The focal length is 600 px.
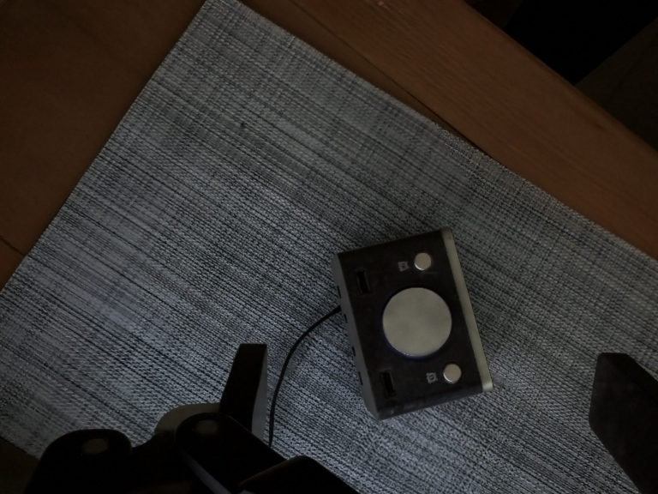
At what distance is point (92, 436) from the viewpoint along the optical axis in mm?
104

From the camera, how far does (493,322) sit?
412 mm

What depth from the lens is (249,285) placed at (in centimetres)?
40.5

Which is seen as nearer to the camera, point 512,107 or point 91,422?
point 91,422

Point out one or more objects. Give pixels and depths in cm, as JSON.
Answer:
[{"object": "black power cable", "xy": [277, 390], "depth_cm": 38.7}, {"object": "small black box", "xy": [400, 370], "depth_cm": 33.7}]

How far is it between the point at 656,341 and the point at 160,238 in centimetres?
34.8

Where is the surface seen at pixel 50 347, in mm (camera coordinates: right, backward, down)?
(-181, -390, 65)

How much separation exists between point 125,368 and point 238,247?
10.7cm

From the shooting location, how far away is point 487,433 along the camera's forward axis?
0.402m

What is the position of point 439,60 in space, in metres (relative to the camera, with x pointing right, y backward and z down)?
(0.079, -0.432, -0.134)

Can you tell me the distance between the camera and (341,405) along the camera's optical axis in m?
0.399

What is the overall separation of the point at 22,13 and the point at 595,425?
440 mm

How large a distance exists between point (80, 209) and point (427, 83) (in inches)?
10.07

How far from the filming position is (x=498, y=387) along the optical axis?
406mm

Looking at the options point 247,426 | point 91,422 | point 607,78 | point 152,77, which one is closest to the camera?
point 247,426

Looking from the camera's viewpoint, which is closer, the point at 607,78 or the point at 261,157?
the point at 261,157

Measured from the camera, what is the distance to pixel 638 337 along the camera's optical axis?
41.5 centimetres

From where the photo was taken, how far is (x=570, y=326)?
1.360 ft
